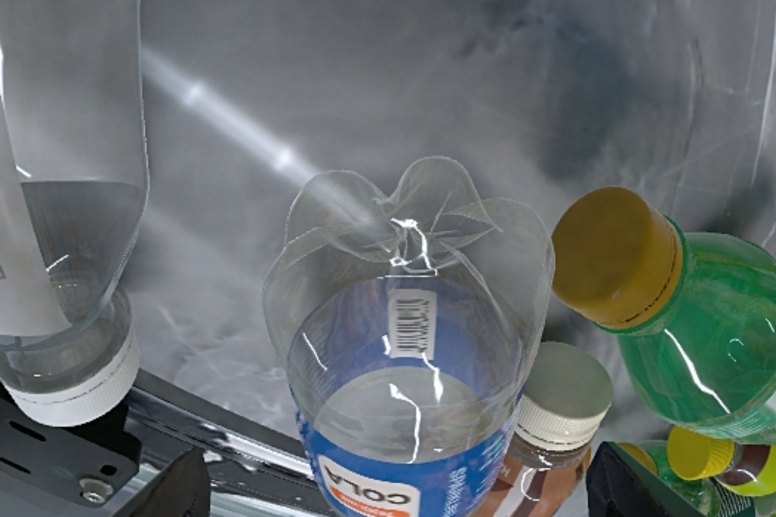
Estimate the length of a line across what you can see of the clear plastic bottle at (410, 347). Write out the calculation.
True span: about 4.9 cm
Endpoints: (262, 304), (525, 381)
Apparent span = sqrt((525 - 262)^2 + (381 - 304)^2) = 274 px
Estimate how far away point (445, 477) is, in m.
0.10
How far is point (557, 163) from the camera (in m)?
0.12
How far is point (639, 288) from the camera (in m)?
0.09
